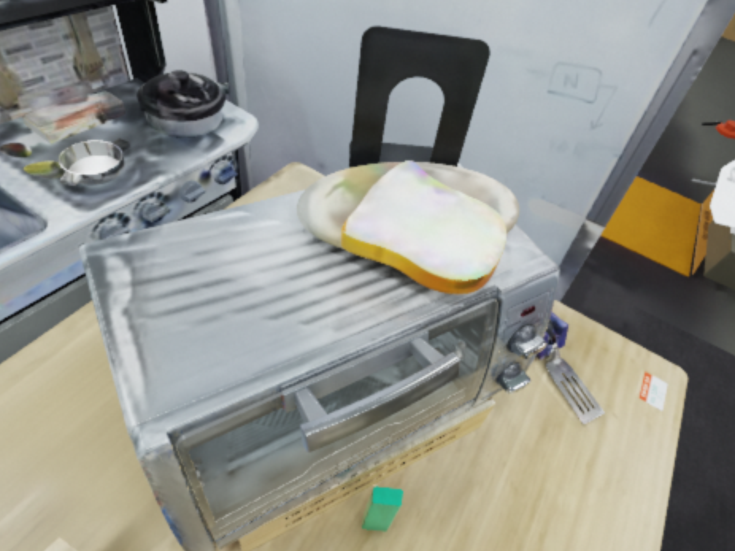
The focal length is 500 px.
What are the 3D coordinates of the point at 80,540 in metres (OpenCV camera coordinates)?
(-0.273, 0.253, 0.522)

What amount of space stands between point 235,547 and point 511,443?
33.3cm

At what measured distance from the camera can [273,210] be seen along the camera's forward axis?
1.606 ft

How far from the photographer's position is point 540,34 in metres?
0.968

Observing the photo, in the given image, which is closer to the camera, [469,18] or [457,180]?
[457,180]

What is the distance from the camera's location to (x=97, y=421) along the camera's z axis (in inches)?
23.46

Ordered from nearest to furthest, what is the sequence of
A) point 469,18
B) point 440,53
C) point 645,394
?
point 440,53
point 645,394
point 469,18

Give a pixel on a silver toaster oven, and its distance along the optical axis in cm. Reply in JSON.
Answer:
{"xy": [283, 388], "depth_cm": 38.1}

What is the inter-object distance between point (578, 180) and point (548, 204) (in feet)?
0.337

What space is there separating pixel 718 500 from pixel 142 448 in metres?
1.730

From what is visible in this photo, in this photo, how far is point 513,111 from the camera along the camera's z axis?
3.620 ft

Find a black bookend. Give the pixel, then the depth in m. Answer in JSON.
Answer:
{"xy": [399, 54], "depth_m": 0.443}

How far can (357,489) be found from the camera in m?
0.562

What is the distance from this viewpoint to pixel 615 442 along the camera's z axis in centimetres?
64.2

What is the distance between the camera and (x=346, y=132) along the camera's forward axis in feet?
4.377

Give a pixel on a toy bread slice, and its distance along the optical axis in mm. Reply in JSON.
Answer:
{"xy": [472, 243], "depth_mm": 427}

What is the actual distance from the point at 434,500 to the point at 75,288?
2.097 feet

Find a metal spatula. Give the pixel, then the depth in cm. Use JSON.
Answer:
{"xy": [554, 366], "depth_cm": 69.8}

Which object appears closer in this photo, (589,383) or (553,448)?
(553,448)

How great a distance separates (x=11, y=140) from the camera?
0.850 metres

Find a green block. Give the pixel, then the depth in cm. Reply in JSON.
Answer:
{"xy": [384, 499], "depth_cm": 48.4}

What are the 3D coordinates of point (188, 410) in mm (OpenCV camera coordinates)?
(-120, 91, 360)
